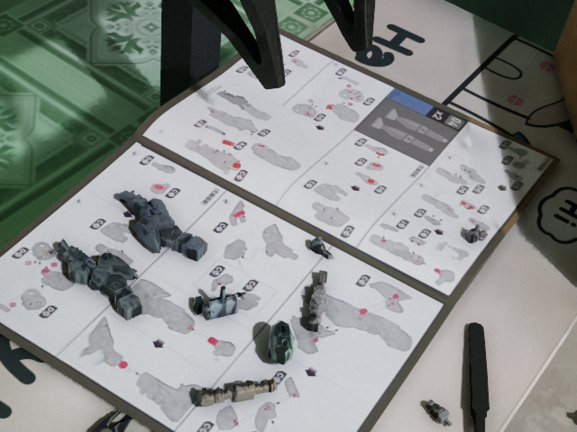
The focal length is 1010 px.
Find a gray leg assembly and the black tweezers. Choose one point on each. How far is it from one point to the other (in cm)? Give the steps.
Gray leg assembly: at (152, 226), depth ≈ 63.6 cm
Black tweezers: at (480, 351), depth ≈ 60.7 cm
Difference in the image plane ≈ 21.4 cm
Depth difference = 63.6 − 60.7 = 2.9 cm
Straight-line distance = √(difference in the image plane² + depth difference²) = √(21.4² + 2.9²) = 21.6 cm
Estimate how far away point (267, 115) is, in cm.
74.1
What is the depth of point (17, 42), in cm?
123.8
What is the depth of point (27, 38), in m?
1.246
